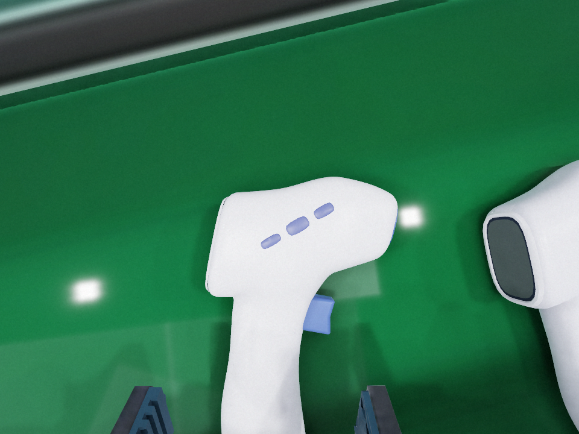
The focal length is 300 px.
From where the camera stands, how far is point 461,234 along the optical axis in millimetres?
171

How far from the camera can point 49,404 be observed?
0.164m

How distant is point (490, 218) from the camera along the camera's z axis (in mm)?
159

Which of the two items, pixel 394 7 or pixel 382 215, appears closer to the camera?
pixel 382 215

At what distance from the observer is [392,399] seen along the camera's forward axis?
0.165 m

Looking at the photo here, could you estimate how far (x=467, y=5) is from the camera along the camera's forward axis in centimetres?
18.1

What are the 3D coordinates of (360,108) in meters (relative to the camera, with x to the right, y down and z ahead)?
(0.042, -0.064, 0.176)

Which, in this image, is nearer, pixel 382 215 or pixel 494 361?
pixel 382 215

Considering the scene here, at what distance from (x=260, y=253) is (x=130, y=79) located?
0.134m

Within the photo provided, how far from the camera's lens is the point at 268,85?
0.580 feet

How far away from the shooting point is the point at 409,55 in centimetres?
17.8

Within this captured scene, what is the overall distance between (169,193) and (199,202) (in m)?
0.019

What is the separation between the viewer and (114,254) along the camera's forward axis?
17.0 cm

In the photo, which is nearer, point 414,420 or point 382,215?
point 382,215

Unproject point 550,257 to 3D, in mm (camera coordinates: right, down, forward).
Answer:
(115, 18, 133)

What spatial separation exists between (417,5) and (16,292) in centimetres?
28.6

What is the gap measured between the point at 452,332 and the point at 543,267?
0.058 m
